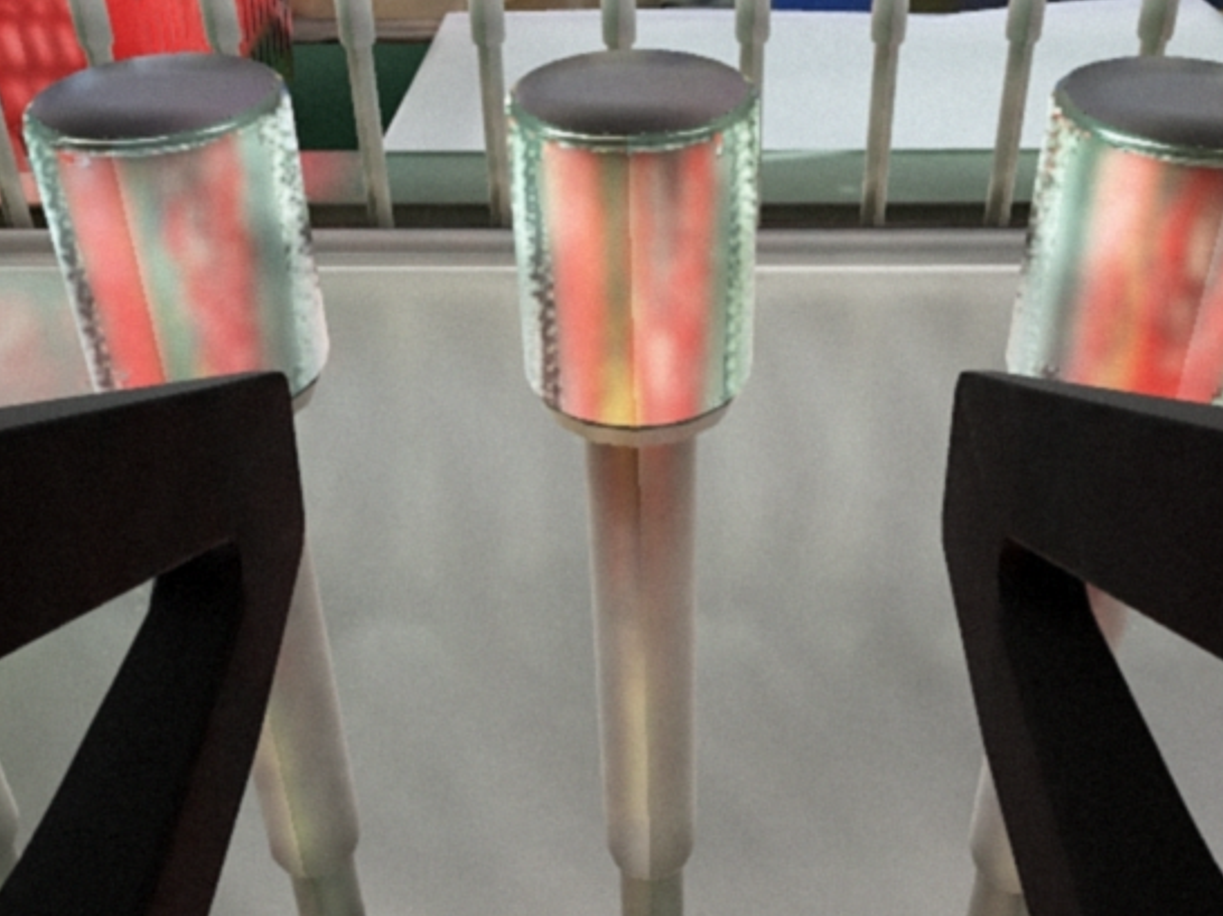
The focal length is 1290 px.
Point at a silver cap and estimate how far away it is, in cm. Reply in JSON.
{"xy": [596, 162], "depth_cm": 11.9}
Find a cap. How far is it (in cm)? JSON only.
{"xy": [1165, 227], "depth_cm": 11.8}
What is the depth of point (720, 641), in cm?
34.7
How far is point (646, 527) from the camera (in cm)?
14.9
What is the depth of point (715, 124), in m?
0.120
